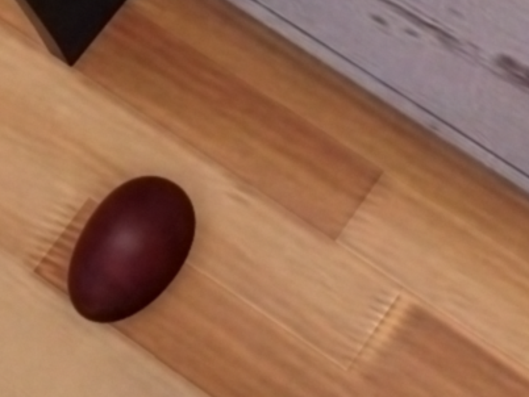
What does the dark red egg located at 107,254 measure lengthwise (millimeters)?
50 mm.
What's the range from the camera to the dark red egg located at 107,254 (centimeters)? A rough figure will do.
29 cm.
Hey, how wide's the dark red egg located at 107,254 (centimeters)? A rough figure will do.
3 cm.
